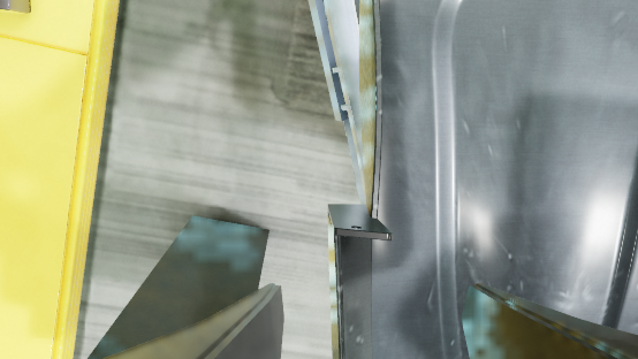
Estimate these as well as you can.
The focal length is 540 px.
Estimate the camera's range to point (293, 319).
(a) 102.0 cm
(b) 63.1 cm
Answer: a
in the picture how much farther away point (509, 252) is than point (221, 312)
(a) 15.1 cm
(b) 7.2 cm
(c) 10.4 cm
Answer: c
the depth at point (195, 180)?
(a) 62.2 cm
(b) 40.2 cm
(c) 26.0 cm
(d) 96.1 cm
Answer: d
I wonder if point (14, 356) is further away from the camera than point (257, 56).
(a) Yes
(b) No
Answer: b
Distance of point (585, 299) from the lens?
(a) 18.6 cm
(b) 9.5 cm
Answer: a
